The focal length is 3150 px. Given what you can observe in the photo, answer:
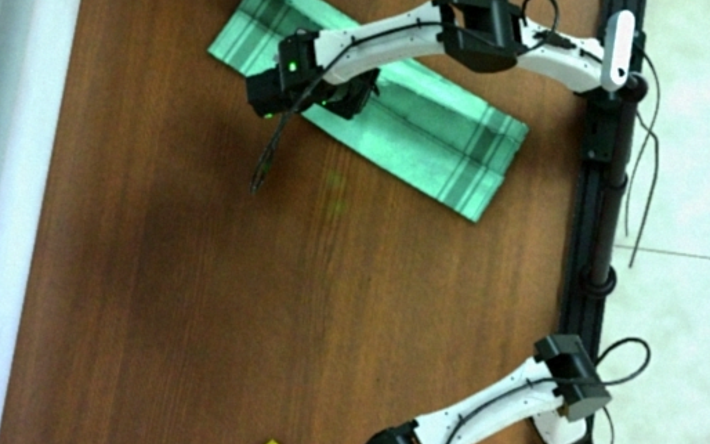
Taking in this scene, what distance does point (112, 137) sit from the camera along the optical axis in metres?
4.445

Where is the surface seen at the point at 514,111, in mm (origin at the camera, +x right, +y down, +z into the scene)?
(225, -156, 4446)

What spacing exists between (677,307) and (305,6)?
1.014 m

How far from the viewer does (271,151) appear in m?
4.321

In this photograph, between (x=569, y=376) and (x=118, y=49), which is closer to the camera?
(x=569, y=376)

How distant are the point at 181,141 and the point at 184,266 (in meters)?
0.182

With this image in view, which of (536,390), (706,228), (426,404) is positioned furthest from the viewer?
(706,228)

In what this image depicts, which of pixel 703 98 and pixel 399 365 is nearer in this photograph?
pixel 399 365

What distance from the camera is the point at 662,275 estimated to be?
515.4 cm

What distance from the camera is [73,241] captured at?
440.3cm

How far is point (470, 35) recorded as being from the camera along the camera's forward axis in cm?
400.8

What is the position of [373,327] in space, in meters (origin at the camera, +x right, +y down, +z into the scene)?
(0.026, 0.145, 4.361)

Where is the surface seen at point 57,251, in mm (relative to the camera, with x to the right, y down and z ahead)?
(-415, 40, 4399)

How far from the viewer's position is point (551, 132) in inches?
174.68

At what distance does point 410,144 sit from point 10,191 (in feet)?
1.975

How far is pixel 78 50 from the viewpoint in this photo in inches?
176.49

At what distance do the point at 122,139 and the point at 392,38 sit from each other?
548mm

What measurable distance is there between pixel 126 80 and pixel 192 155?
0.147m

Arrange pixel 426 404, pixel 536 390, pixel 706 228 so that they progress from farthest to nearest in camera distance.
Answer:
pixel 706 228, pixel 426 404, pixel 536 390

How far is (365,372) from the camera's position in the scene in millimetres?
4342

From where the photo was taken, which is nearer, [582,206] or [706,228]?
[582,206]

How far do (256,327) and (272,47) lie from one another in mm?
407

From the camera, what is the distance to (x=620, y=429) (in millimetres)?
5082
